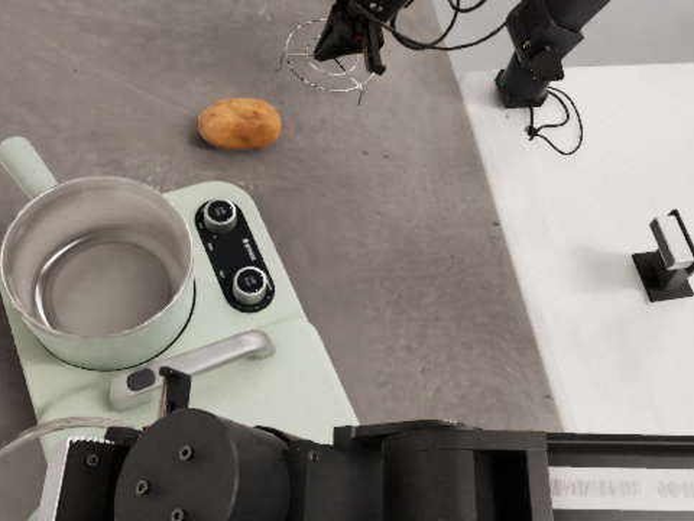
Depth estimate for the orange brown potato at pixel (258, 125), please. In meters, please.
0.810

How far from the camera would you say the green pot at pixel (97, 240) is, in meters?
0.700

Estimate the distance from the camera to the spot at (259, 188). In meters, please.
0.827

